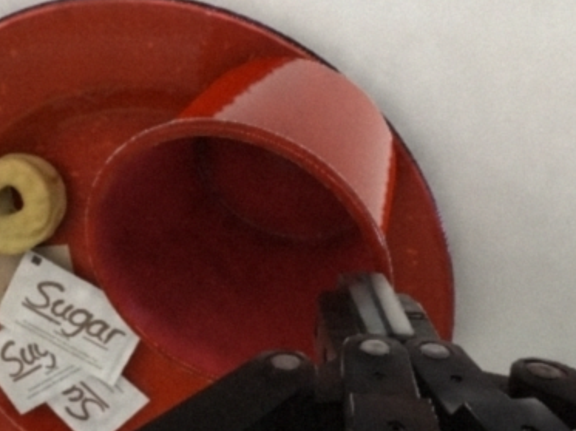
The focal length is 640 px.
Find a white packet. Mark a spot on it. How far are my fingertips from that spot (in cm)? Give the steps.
Where the fingertips would meet: pixel (354, 309), depth ≈ 16.7 cm
White packet: pixel (47, 288), depth ≈ 28.1 cm
Forward = object depth − fingertip depth = 28.1 − 16.7 = 11.4 cm
Right of the fingertips ≈ -11.1 cm
Down from the fingertips ≈ 1.1 cm
Total distance = √(forward² + right² + down²) = √(11.4² + (-11.1)² + 1.1²) = 15.9 cm
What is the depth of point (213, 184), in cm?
26.5
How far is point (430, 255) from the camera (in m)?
0.24
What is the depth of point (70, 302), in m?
0.28
